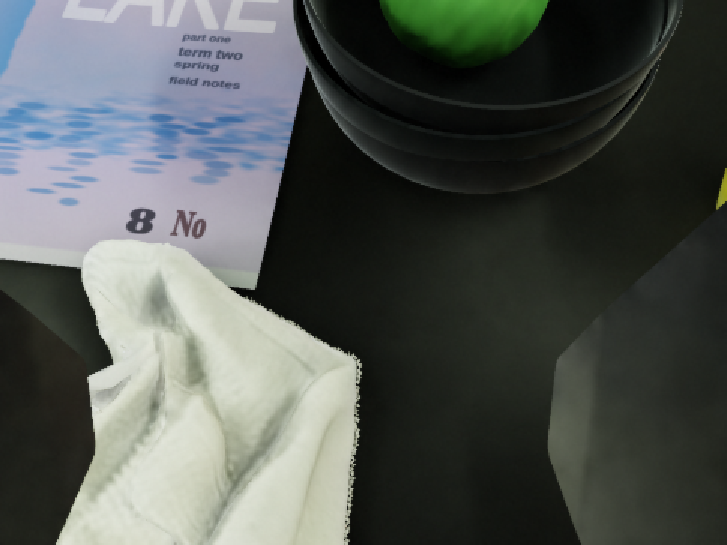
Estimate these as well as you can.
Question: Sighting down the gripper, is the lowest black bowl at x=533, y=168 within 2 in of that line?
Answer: no

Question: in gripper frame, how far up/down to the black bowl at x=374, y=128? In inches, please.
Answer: down 1.8 in

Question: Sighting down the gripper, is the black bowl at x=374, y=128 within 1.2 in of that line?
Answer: no

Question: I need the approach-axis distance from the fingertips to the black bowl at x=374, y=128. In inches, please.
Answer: 11.5 in

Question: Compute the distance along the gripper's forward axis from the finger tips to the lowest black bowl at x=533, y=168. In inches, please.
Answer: 11.5 in

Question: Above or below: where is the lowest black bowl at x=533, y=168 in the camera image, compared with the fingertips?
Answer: above

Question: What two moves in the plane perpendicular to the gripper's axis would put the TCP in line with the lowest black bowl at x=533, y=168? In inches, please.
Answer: right 3.3 in, down 2.5 in

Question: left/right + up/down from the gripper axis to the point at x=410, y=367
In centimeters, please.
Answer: right 3.2 cm, down 14.8 cm

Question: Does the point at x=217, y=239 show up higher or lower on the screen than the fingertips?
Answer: higher

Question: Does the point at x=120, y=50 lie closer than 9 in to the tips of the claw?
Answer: no

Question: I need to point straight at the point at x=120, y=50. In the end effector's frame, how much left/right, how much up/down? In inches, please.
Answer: left 4.7 in, down 1.4 in

